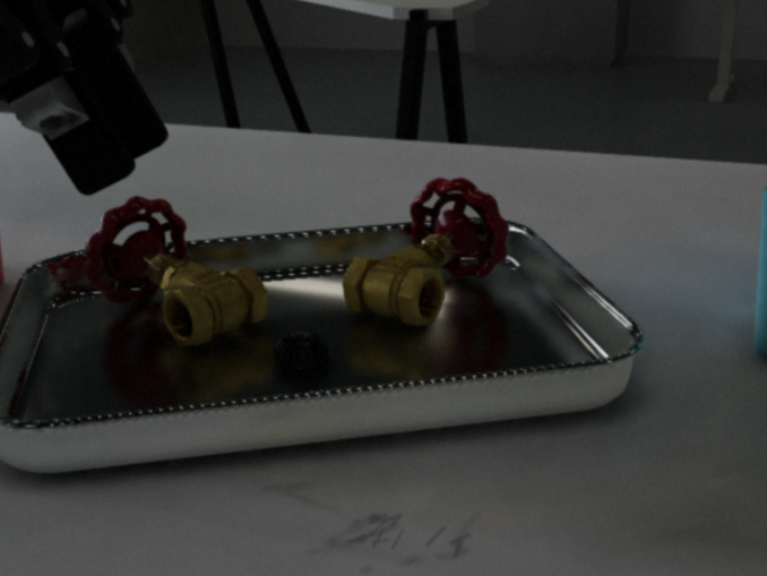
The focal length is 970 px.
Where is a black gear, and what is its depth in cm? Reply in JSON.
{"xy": [304, 355], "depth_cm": 36.5}
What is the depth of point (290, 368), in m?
0.369
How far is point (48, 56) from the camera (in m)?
0.304
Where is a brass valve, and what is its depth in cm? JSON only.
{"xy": [194, 301], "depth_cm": 37.7}
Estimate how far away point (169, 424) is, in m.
0.303
